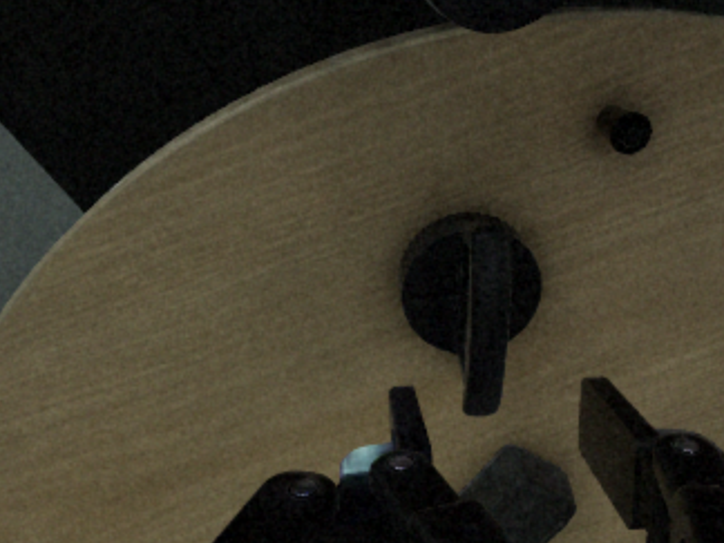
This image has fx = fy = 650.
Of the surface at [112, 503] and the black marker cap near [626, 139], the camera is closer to the black marker cap near [626, 139].
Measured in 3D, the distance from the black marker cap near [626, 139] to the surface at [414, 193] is 9.7 cm.
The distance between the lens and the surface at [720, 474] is 11.0 cm.
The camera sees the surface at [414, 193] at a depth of 30.5 cm.
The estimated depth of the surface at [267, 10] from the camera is 91.2 cm.
